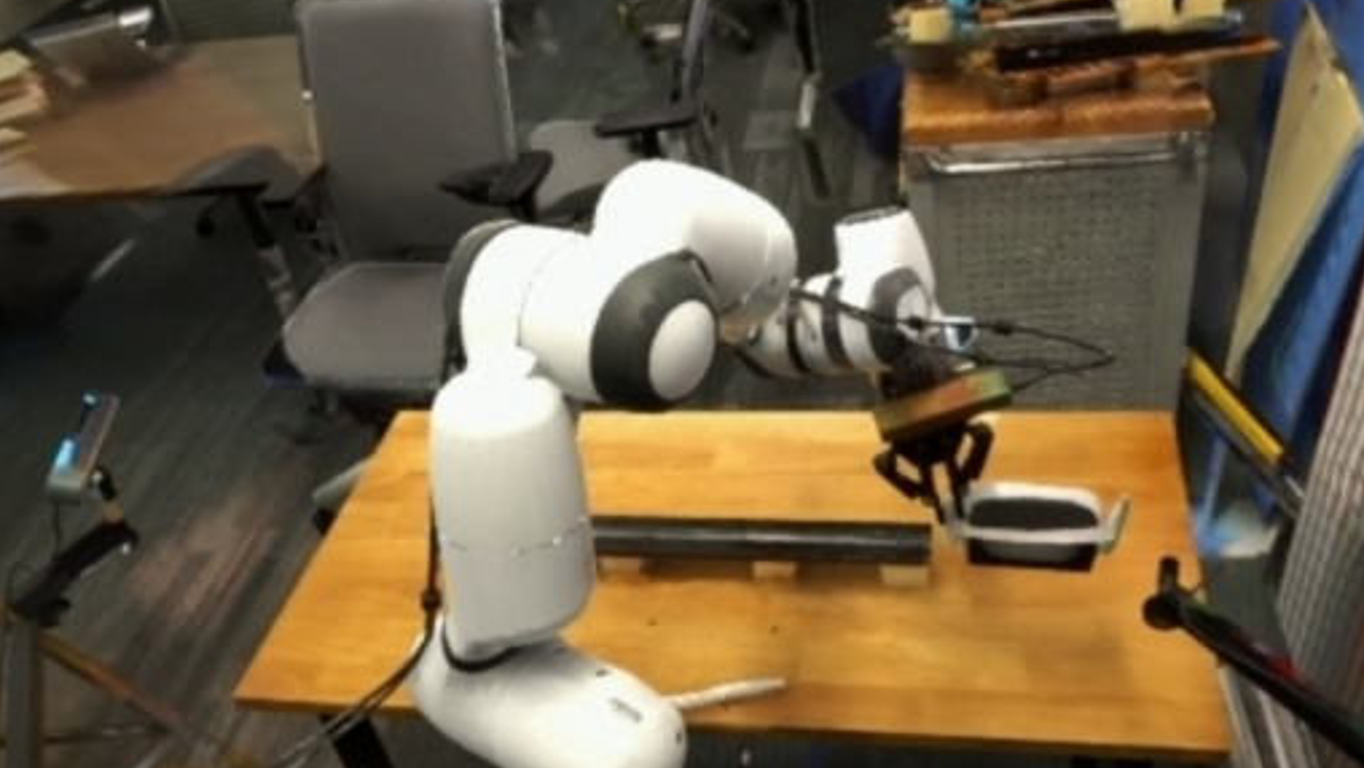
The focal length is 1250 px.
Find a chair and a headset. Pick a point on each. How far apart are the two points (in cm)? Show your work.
Chair: at (374, 122), depth ≈ 281.0 cm
Headset: at (992, 535), depth ≈ 132.7 cm
Gap in the image plane ≈ 136.1 cm
Depth gap = 281.0 − 132.7 = 148.3 cm
Distance = √(gap in the image plane² + depth gap²) = √(136.1² + 148.3²) = 201.3 cm
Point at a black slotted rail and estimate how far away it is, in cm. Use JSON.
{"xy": [788, 538], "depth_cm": 161.9}
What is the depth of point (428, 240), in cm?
291.9
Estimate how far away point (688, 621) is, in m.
1.593
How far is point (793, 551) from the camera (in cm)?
158.5
